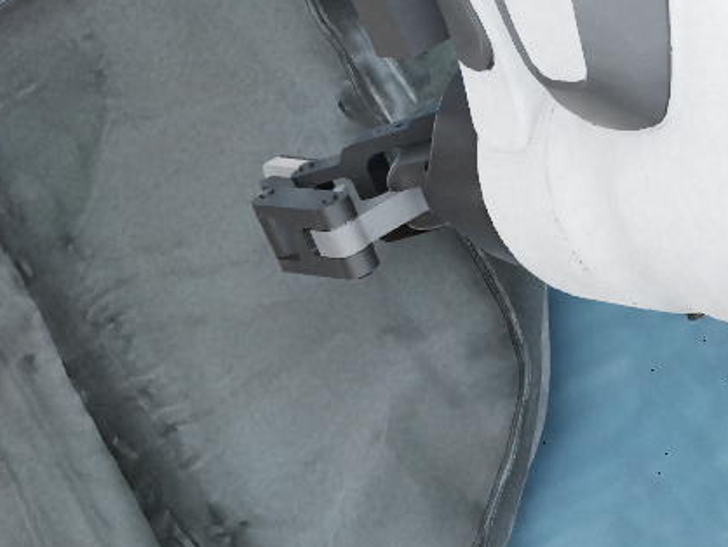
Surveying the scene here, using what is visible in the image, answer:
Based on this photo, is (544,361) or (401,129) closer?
(401,129)

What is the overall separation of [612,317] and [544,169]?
0.303 meters

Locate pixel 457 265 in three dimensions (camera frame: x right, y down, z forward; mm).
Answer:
(32, -3, 1276)

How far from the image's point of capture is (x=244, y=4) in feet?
4.221

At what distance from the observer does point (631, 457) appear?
1329 mm

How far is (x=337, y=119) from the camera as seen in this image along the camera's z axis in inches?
50.39

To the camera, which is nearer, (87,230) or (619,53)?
(619,53)

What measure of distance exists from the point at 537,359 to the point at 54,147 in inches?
7.31

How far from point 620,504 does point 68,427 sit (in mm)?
201

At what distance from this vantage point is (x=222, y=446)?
1.290 meters

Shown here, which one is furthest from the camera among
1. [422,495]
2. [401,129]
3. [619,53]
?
[422,495]

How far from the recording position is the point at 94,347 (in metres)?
1.295

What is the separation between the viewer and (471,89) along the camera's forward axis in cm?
106.7

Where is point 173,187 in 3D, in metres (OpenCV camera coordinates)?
(-0.066, -0.030, 1.293)

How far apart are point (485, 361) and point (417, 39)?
231 millimetres

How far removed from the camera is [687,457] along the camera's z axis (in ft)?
4.360

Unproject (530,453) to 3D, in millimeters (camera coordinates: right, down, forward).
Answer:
(59, 64, 1318)

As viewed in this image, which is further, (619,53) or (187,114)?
(187,114)

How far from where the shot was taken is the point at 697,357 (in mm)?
1332

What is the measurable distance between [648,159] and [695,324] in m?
0.362

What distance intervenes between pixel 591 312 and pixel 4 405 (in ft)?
0.700

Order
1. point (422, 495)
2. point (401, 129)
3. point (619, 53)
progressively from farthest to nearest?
point (422, 495)
point (401, 129)
point (619, 53)

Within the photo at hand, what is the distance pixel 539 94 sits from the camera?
1043 millimetres
